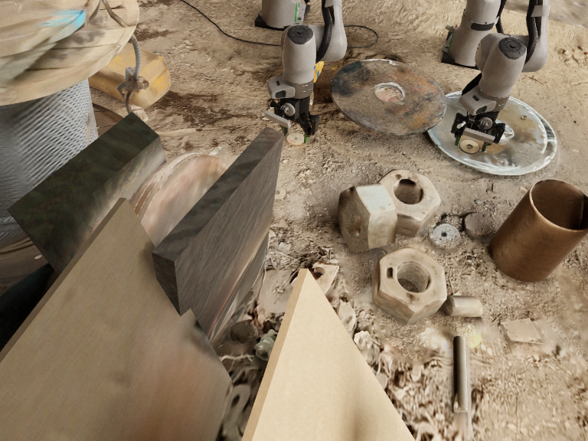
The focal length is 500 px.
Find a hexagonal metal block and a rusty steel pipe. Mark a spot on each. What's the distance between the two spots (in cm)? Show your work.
Hexagonal metal block: pixel (364, 220), depth ≈ 118.5 cm
Rusty steel pipe: pixel (551, 205), depth ≈ 126.1 cm
Offset in the image plane ≈ 48.1 cm
Depth offset = 126.1 - 118.5 = 7.6 cm
Distance = √(offset in the image plane² + depth offset²) = √(48.1² + 7.6²) = 48.7 cm
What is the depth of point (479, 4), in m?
1.70
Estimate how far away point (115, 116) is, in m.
1.56
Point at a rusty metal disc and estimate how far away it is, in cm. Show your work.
Position in the image: (352, 78)
Opposite edges: (330, 85), (446, 108)
Size in the image = √((446 - 330)² + (108 - 85)²) = 118 px
True size ≈ 37.0 cm
Depth = focal length · true size / size in the image = 500 · 37.0 / 118 = 156.8 cm
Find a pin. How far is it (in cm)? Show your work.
Position in the image: (462, 378)
Opposite edges: (459, 336), (460, 412)
Size in the image = √((460 - 459)² + (412 - 336)²) = 76 px
True size ≈ 16.4 cm
Depth = focal length · true size / size in the image = 500 · 16.4 / 76 = 107.9 cm
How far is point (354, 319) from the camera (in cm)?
111.3
